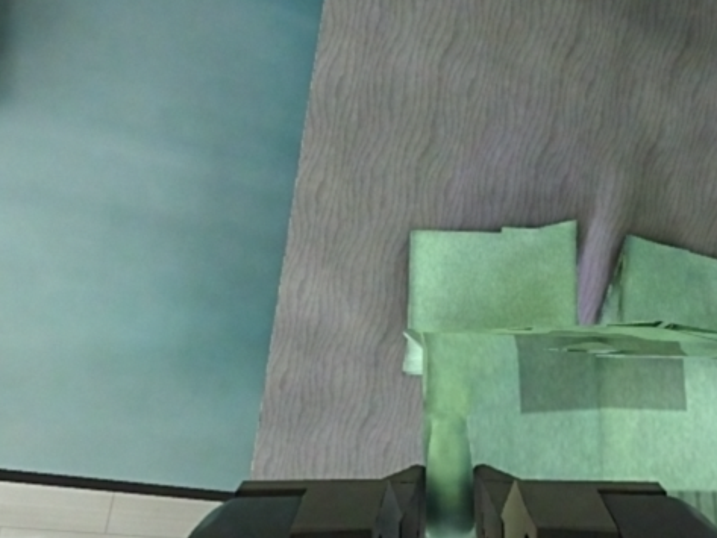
<question>Say how much deeper the spot at x=70, y=172 sits than the spot at x=450, y=399. Answer in a sentence.</question>
<answer>The extra depth of the spot at x=70, y=172 over the spot at x=450, y=399 is 259 mm.</answer>
<question>Is the spot at x=402, y=291 nearer the camera than the spot at x=478, y=494 is?</question>
<answer>no</answer>
<question>Tell me which of the spot at x=651, y=106 and the spot at x=91, y=293 is more distant from the lens. Answer in a sentence.</question>
<answer>Of the spot at x=651, y=106 and the spot at x=91, y=293, the more remote from the camera is the spot at x=91, y=293.</answer>
<question>Depth of the spot at x=250, y=281 from the viewer? Answer in a sentence.</question>
<answer>Seen from the camera, the spot at x=250, y=281 lies at a depth of 476 mm.</answer>
